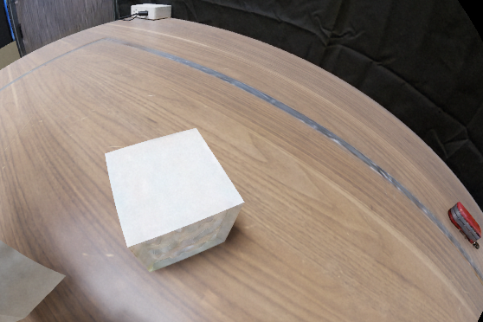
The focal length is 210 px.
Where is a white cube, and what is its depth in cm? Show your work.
Pixel: (170, 177)
Endpoints: (118, 216), (229, 179)
Span in pixels = √((229 − 118)² + (216 − 179)²) = 117 px
Physical span ≈ 5.2 cm
Depth = focal length × physical span ÷ span in pixels = 210 × 5.2 ÷ 117 = 9.3 cm
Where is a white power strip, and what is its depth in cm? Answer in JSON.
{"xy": [161, 11], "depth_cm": 49.1}
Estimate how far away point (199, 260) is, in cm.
12.3
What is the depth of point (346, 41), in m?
0.316
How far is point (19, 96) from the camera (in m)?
0.215
